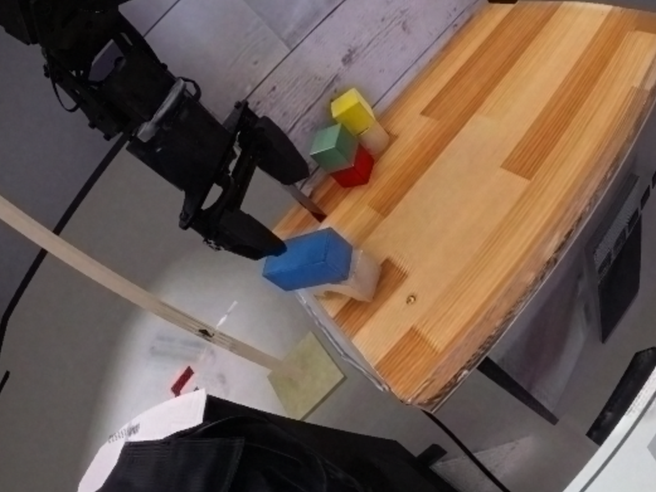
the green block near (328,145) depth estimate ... 33.9 cm
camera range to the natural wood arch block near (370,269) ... 30.2 cm
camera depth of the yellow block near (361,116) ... 35.6 cm
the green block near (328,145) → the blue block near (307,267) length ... 11.7 cm
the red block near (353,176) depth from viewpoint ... 36.9 cm
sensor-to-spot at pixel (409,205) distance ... 32.8 cm
